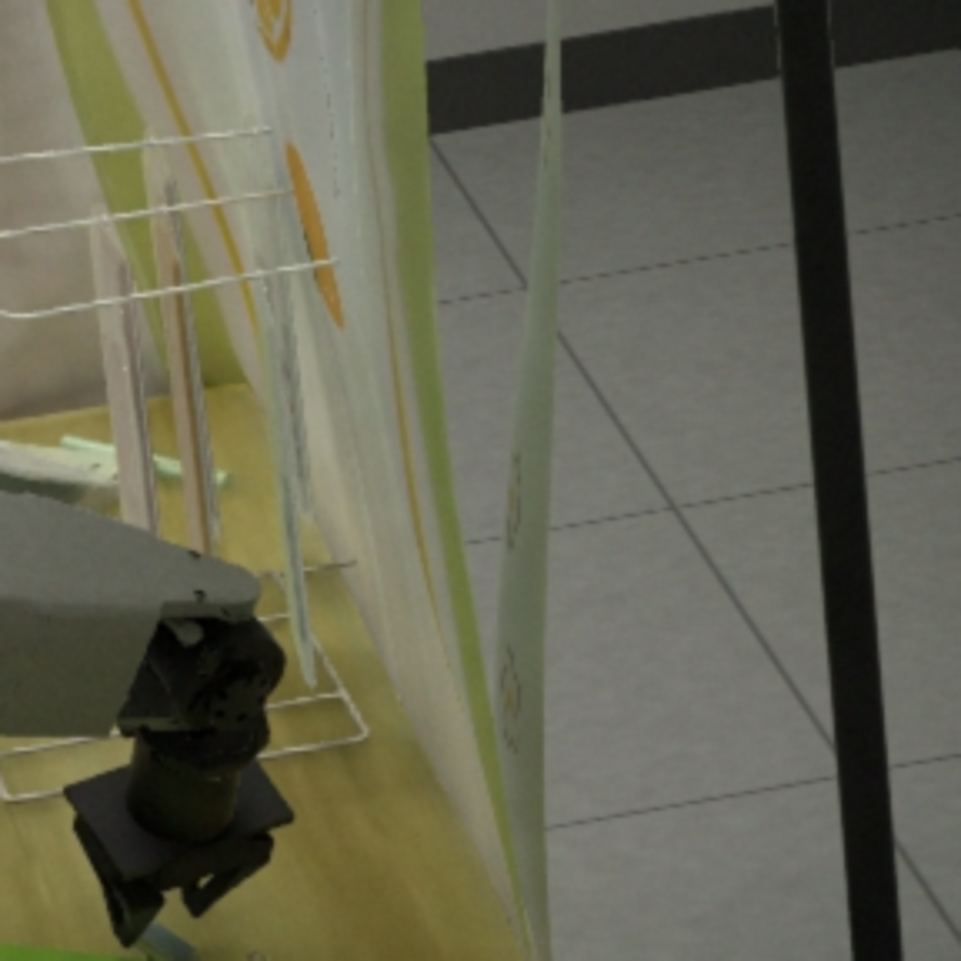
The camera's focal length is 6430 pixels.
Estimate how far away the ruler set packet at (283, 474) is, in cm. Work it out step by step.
Physical span: about 24.0 cm
Edges: (258, 257), (307, 683)
Apparent span = sqrt((307 - 258)^2 + (683 - 257)^2) = 429 px
Depth = focal length * physical span / apparent span = 6430 * 24.0 / 429 = 359.7 cm
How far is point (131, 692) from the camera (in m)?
3.26
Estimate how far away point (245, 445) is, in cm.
405.6
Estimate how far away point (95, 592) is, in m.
3.17
